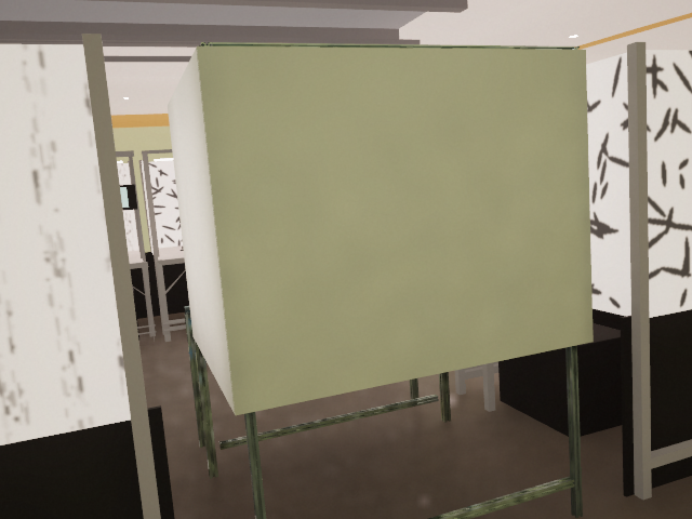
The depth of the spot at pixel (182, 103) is 206 cm.
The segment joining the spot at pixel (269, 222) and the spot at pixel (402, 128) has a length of 50 cm.
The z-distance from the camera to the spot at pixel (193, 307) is 256 cm.
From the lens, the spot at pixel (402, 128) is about 182 cm away.
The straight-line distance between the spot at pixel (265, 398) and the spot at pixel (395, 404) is 151 cm.
